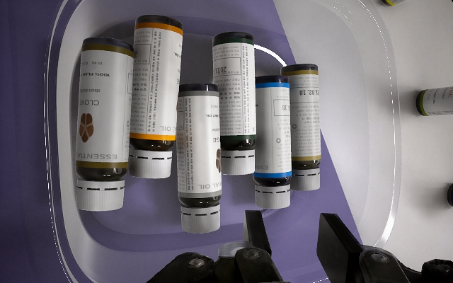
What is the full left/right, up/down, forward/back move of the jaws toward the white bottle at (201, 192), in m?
left: 0.042 m, up: 0.012 m, forward: 0.020 m
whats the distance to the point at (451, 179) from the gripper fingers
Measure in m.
0.257 m
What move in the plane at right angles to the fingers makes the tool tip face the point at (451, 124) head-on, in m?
right: 0.188 m, up: 0.020 m
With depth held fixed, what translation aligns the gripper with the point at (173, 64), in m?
left: 0.054 m, up: 0.076 m
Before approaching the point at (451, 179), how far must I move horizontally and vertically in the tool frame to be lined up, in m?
right: 0.189 m, down: 0.031 m
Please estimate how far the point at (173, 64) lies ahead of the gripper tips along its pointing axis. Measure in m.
0.023 m
